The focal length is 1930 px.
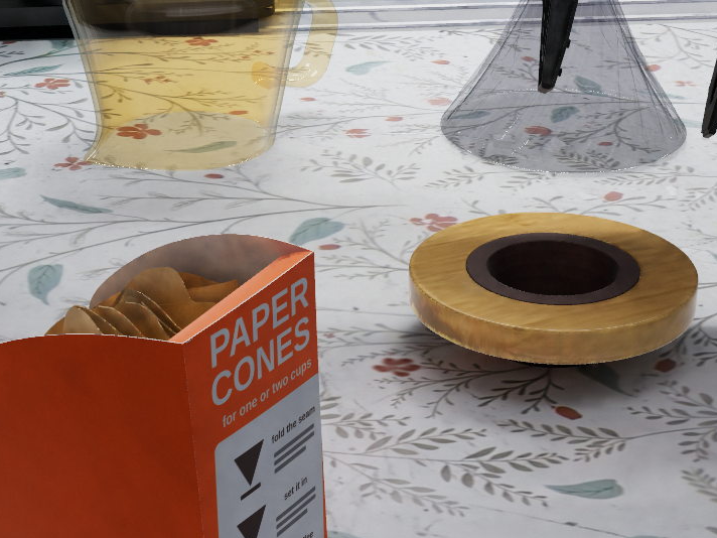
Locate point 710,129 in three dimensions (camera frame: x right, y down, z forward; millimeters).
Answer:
(123, -49, 677)

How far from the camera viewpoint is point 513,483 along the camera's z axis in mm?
591

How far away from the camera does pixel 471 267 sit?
0.668m

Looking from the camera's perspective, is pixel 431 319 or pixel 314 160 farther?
pixel 314 160

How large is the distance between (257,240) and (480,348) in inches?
6.95

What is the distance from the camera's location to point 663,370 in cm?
66.0

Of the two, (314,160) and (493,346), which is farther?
(314,160)

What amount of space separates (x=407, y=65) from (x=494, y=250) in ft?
0.936

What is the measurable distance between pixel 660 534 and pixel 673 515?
1.2 centimetres

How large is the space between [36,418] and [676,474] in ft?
0.744

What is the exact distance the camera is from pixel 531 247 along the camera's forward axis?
2.263 feet

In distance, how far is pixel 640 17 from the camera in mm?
1037

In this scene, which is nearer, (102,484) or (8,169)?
(102,484)

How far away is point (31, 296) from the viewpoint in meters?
0.708

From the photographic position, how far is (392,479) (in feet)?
1.945

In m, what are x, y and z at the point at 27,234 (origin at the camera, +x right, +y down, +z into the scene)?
(-0.130, -0.014, 0.760)

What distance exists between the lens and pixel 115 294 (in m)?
0.513
